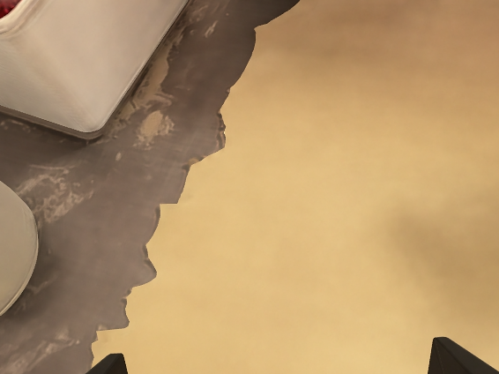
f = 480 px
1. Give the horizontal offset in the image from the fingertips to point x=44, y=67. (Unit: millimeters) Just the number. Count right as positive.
-105
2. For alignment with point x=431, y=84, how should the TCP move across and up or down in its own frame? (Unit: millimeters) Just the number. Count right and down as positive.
89, -24
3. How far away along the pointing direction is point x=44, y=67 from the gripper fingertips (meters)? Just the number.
0.155
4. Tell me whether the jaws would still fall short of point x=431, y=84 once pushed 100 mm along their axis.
Yep
